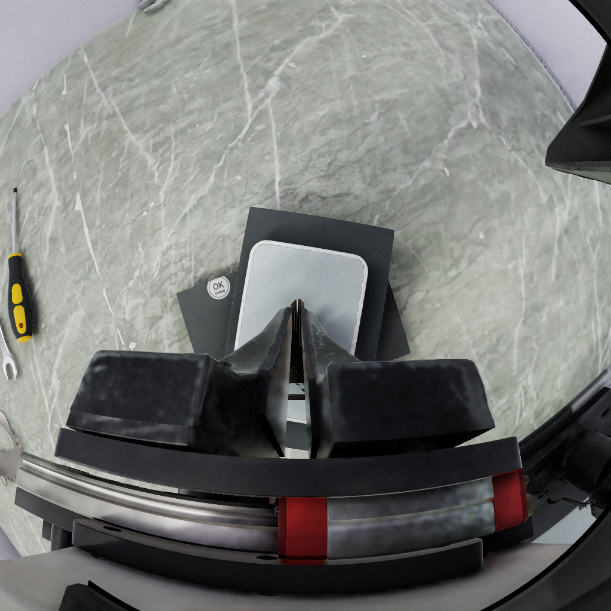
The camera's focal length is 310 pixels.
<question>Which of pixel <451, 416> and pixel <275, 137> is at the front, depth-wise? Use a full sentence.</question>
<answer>Checking pixel <451, 416> against pixel <275, 137>, the one with less depth is pixel <451, 416>.</answer>
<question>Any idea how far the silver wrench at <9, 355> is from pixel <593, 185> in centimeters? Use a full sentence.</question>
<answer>The straight-line distance between the silver wrench at <9, 355> and pixel <593, 185> is 73.8 centimetres.</answer>
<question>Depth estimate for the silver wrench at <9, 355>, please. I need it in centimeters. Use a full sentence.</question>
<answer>Seen from the camera, the silver wrench at <9, 355> lies at a depth of 25.0 centimetres.</answer>
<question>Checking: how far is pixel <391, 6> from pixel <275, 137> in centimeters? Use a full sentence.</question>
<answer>distance from pixel <391, 6> to pixel <275, 137> is roughly 25.6 centimetres</answer>
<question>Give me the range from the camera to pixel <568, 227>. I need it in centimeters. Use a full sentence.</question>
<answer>The camera sees pixel <568, 227> at a depth of 24.8 centimetres.</answer>
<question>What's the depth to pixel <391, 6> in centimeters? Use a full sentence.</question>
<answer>Relative to the camera, pixel <391, 6> sits at a depth of 24.9 centimetres.</answer>
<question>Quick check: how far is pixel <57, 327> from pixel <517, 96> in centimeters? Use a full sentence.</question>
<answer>Between pixel <57, 327> and pixel <517, 96>, the distance is 57.4 centimetres.</answer>
